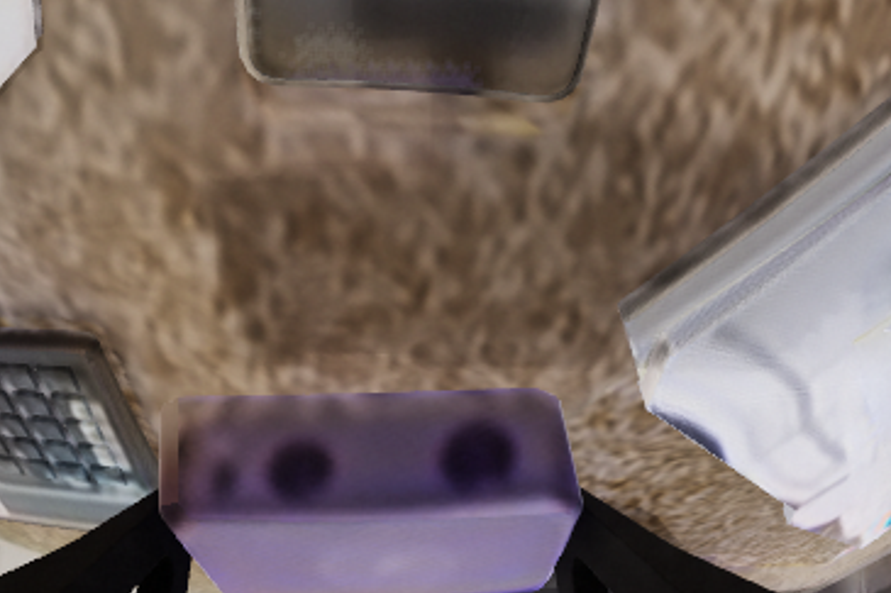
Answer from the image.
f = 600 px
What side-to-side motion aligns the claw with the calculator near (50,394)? 12.5 centimetres to the left
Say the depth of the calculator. about 20.1 centimetres
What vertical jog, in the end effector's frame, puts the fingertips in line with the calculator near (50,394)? 2.7 centimetres down
